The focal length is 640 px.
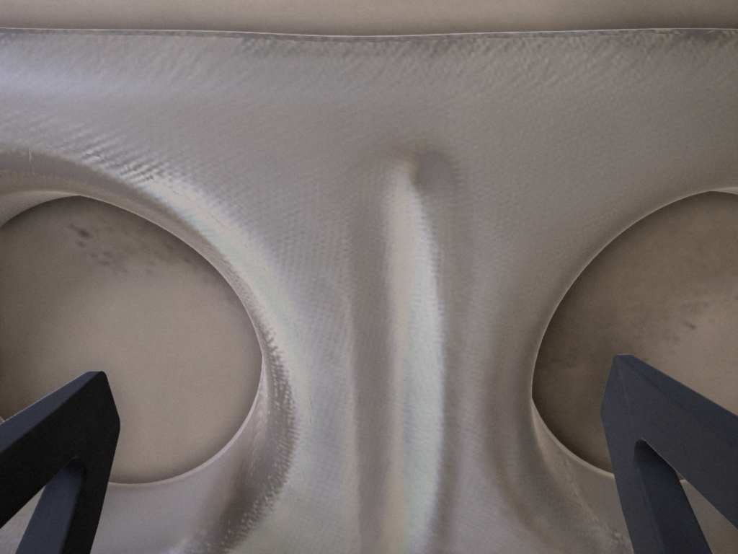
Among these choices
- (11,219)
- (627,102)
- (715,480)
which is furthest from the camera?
(11,219)

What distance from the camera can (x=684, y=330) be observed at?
13.9 centimetres

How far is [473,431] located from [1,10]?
0.12 m

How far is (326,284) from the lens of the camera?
0.11 m

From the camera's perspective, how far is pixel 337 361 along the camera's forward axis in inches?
4.41

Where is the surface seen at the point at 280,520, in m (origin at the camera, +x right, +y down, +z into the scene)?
(-0.017, 0.046, 0.122)

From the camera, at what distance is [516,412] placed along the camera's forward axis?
0.381 ft

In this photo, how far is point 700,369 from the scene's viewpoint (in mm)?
142

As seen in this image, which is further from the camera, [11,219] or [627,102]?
[11,219]

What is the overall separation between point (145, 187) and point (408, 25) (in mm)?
56

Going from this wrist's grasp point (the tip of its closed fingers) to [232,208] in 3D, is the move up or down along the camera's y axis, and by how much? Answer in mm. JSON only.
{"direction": "up", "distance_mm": 32}

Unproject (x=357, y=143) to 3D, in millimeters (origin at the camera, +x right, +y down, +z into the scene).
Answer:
(-2, -22, 105)

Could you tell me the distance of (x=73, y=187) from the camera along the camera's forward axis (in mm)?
110

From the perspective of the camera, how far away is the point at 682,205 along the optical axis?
13.0cm

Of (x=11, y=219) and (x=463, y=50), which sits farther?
(x=11, y=219)

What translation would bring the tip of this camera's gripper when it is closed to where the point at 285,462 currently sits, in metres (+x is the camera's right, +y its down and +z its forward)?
(-0.014, 0.014, 0.003)

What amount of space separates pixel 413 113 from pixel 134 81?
0.152 feet

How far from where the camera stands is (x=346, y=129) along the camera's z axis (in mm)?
105

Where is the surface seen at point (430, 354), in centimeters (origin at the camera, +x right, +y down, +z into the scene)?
(1.1, 1.4, 11.3)

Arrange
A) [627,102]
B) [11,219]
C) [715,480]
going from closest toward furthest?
1. [715,480]
2. [627,102]
3. [11,219]

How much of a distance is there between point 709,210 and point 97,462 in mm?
126

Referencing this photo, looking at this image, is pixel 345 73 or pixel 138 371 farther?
pixel 138 371

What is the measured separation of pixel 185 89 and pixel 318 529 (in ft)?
0.28

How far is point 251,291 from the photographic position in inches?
4.33

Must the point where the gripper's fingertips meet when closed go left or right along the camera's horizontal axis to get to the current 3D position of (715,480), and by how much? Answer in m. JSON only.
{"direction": "right", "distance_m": 0.045}

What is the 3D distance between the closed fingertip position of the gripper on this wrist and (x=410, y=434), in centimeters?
1.4

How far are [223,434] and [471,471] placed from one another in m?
0.06
